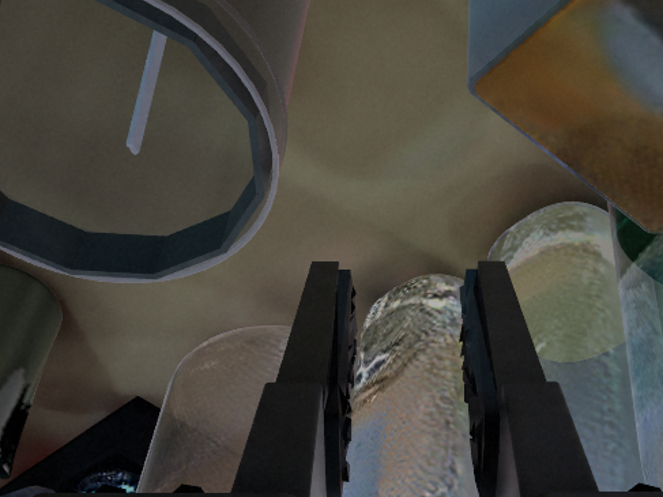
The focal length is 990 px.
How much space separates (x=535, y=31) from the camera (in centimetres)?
33.1

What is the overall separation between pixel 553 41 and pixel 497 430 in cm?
23.0

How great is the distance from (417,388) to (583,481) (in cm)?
36.6

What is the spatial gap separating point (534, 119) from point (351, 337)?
0.736 feet

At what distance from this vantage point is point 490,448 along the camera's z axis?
0.128m

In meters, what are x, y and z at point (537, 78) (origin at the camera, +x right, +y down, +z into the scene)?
(0.072, -0.060, 0.342)

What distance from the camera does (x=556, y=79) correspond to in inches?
13.45

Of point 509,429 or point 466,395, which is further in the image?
point 466,395

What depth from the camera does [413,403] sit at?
1.529 ft

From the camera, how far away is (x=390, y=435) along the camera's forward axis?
461 millimetres

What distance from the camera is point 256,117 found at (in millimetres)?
228

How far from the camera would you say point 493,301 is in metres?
0.150

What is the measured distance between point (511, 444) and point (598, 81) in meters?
0.250

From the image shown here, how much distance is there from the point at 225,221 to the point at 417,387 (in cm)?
23.0

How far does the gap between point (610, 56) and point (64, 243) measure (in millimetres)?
188

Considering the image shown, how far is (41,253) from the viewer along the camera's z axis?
0.883ft

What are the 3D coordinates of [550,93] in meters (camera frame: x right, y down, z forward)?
(0.077, -0.055, 0.346)

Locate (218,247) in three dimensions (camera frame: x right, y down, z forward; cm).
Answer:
(-2.9, 0.0, 25.9)

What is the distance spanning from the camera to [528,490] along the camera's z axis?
4.21 inches
